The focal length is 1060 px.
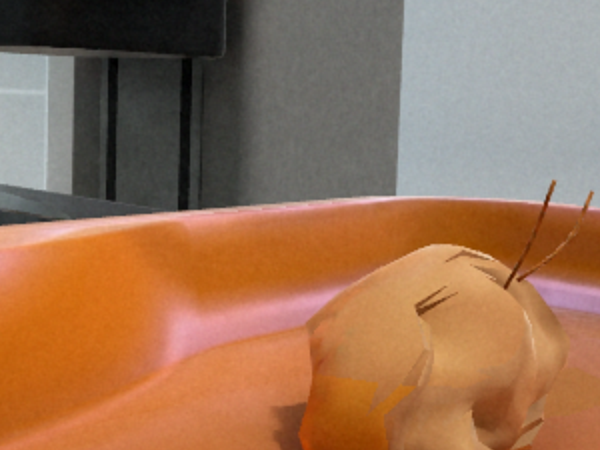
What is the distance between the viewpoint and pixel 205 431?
13.3 cm

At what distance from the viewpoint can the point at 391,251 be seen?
227 mm

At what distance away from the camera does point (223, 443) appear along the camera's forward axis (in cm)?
12.9

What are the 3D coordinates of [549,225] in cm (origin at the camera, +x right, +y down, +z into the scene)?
(5.6, 0.0, 23.6)

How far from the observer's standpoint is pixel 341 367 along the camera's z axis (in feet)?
0.398

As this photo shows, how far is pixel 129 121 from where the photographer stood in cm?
72.9

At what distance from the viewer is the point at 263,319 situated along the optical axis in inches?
7.37

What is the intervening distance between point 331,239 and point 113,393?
0.262 feet

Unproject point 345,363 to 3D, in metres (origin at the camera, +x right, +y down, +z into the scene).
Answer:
(0.005, 0.016, 0.121)

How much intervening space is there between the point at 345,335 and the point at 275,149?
0.547m

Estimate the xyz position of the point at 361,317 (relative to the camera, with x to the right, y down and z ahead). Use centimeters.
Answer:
(0.7, 1.1, 12.5)

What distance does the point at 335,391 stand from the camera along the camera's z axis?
0.120 m

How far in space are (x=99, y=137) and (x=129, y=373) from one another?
2.031 ft

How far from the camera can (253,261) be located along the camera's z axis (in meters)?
0.199

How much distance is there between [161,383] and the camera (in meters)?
0.154

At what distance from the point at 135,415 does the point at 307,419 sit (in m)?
0.027
